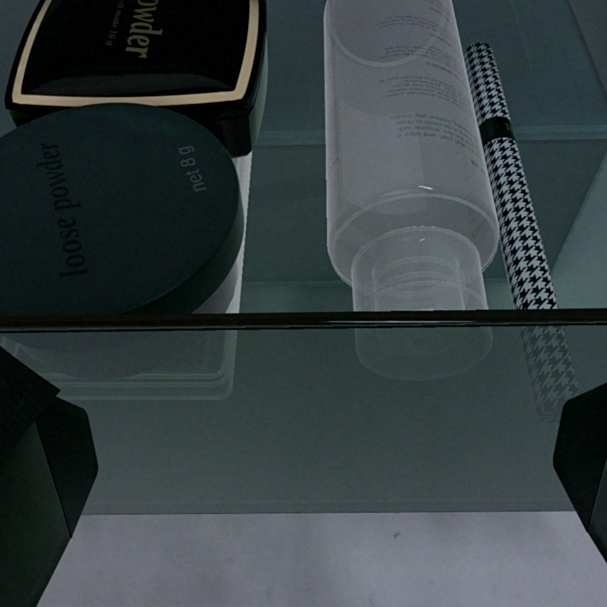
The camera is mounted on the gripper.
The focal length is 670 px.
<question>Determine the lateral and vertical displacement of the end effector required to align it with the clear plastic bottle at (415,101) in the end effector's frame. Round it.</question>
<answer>2 cm right, 3 cm up.</answer>
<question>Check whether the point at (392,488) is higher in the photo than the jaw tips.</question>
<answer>No.</answer>
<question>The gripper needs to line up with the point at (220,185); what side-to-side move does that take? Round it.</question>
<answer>2 cm left.</answer>
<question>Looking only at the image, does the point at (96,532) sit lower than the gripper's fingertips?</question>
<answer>Yes.</answer>
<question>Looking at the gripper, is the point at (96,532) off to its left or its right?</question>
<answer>Left.</answer>
